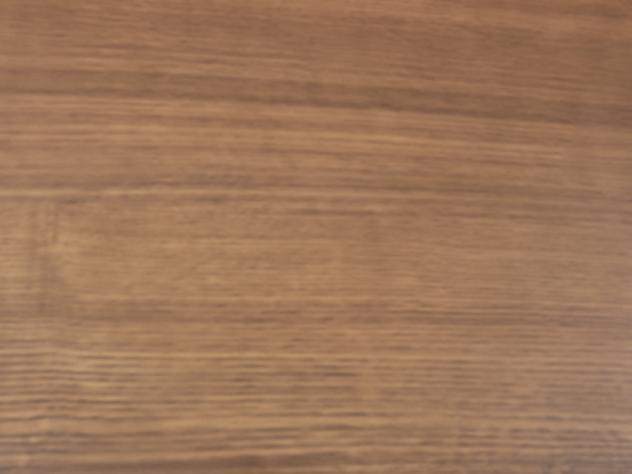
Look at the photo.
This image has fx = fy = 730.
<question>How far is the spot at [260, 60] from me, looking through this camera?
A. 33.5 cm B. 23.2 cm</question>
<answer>A. 33.5 cm</answer>
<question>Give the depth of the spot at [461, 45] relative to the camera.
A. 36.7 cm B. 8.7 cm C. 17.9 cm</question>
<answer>A. 36.7 cm</answer>
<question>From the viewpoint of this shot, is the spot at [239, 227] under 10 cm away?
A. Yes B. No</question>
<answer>B. No</answer>
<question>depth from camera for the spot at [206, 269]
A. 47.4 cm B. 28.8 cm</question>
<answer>B. 28.8 cm</answer>
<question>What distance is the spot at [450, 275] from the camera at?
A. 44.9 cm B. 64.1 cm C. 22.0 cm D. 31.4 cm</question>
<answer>D. 31.4 cm</answer>
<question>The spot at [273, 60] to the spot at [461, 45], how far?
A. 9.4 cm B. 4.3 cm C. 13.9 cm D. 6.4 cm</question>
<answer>A. 9.4 cm</answer>
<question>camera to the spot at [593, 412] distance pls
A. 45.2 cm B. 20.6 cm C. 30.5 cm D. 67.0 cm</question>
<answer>C. 30.5 cm</answer>
